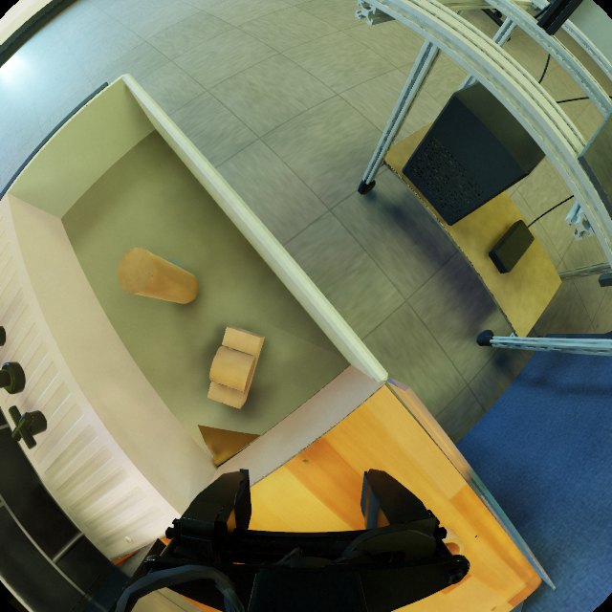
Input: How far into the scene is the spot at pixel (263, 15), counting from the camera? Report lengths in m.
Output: 0.78 metres.
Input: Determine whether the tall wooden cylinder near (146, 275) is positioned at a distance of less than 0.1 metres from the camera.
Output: No.
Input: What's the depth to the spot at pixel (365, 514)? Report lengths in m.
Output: 0.10 metres.
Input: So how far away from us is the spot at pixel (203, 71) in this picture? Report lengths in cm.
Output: 74 centimetres.
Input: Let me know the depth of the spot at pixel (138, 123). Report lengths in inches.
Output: 9 inches.
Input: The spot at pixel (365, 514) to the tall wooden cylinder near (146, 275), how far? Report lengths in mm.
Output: 177 millimetres.
